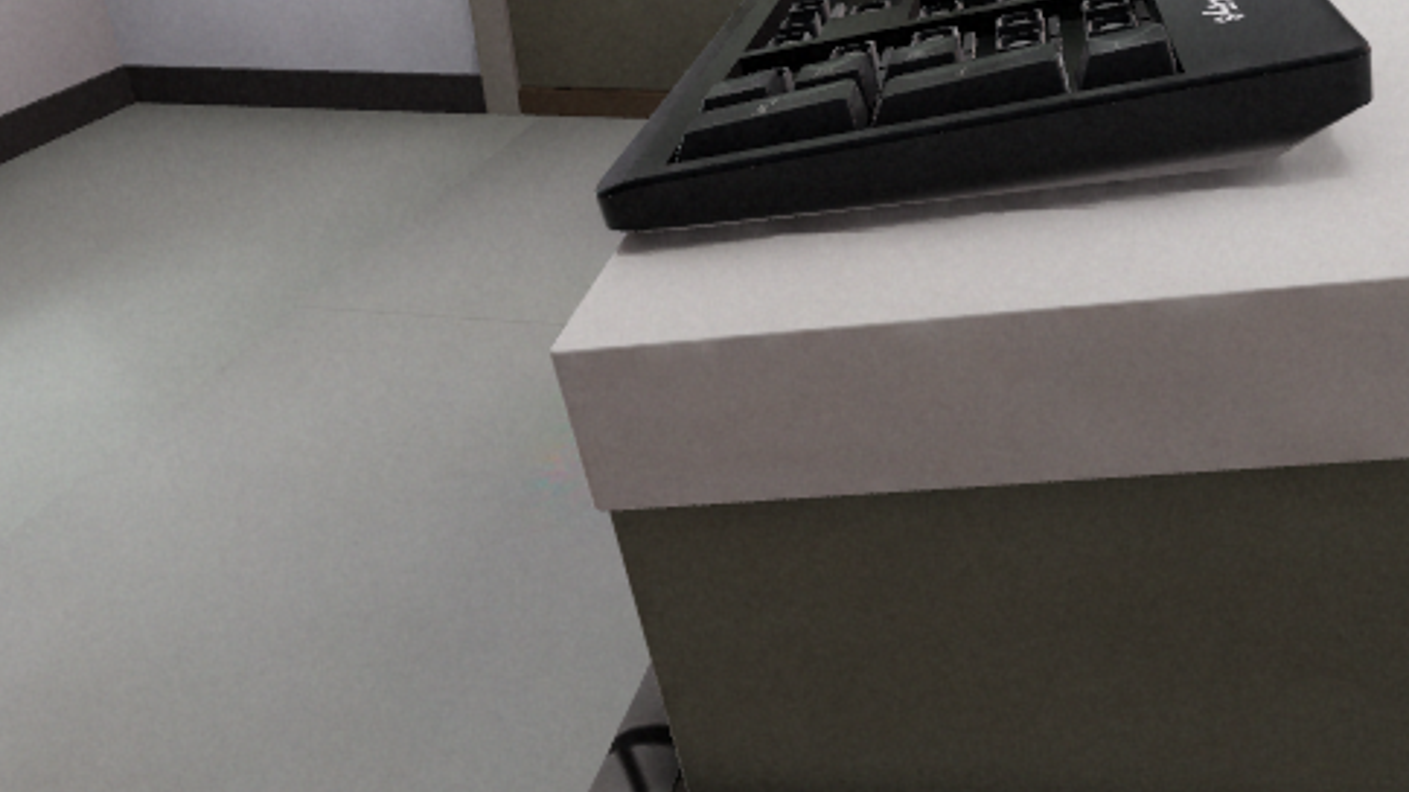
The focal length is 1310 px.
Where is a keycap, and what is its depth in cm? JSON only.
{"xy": [758, 123], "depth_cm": 24.7}
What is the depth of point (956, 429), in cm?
21.4
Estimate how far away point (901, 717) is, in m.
0.247
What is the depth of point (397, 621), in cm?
105.4
